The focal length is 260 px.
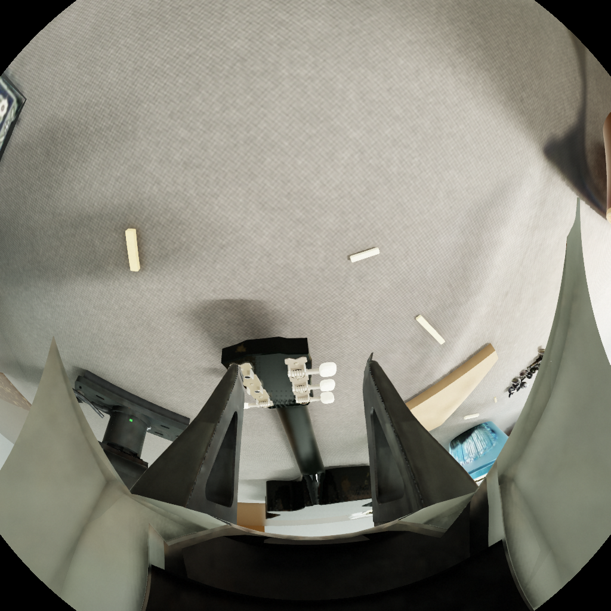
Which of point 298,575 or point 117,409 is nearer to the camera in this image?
point 298,575

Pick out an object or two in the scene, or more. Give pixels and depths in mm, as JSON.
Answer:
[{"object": "board", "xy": [445, 391], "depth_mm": 342}, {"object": "cream nut", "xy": [133, 253], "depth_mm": 183}, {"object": "black guitar", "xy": [330, 491], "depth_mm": 508}]

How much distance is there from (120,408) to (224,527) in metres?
0.404

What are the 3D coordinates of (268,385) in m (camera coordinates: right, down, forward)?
(-0.034, 0.074, 0.234)

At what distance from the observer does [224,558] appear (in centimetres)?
1.0

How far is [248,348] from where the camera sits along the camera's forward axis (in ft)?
0.628

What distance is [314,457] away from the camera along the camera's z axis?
42.7 centimetres

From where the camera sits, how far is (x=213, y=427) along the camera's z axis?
0.241 feet

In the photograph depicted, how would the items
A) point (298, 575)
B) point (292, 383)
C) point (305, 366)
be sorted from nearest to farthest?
point (298, 575), point (305, 366), point (292, 383)

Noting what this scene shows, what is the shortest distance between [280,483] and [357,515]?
2.552 ft

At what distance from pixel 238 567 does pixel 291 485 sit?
0.757 meters

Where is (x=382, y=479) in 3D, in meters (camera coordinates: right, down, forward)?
(0.032, 0.072, 0.089)

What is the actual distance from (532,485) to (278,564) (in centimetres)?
2.0

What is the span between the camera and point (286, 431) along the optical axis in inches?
13.62

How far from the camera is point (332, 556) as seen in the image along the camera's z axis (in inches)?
0.48

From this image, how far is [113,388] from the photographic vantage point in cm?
29.9

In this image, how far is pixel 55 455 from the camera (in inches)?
0.36

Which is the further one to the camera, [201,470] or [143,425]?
[143,425]
